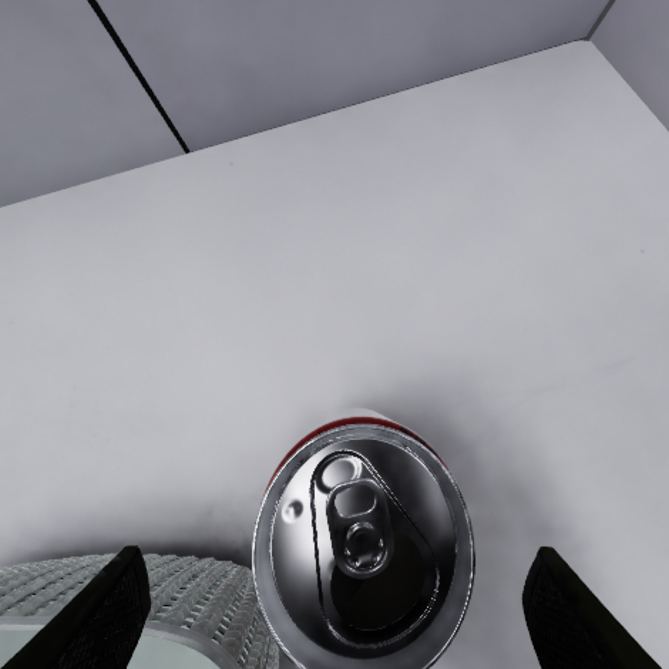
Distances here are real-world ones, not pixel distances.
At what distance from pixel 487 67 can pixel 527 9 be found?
5.2cm

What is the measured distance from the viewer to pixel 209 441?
24.8 centimetres

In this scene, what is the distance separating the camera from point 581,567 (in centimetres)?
22.3

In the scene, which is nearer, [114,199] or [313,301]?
[313,301]

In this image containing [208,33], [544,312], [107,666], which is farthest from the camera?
[544,312]

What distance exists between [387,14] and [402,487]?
295 mm

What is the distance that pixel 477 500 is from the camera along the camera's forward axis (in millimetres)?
232

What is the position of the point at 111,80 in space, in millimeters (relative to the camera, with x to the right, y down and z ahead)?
(-142, -168, 211)

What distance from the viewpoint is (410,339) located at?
25.0cm

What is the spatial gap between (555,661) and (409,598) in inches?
1.48

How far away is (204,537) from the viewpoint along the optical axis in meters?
0.24

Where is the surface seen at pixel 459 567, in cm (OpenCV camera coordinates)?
(3.2, 5.5, 9.7)

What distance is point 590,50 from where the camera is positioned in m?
0.28

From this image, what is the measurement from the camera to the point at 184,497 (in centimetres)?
24.4

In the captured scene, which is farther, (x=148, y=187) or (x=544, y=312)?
(x=148, y=187)

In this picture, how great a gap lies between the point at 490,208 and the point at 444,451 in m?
0.19

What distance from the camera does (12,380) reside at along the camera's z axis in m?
0.26
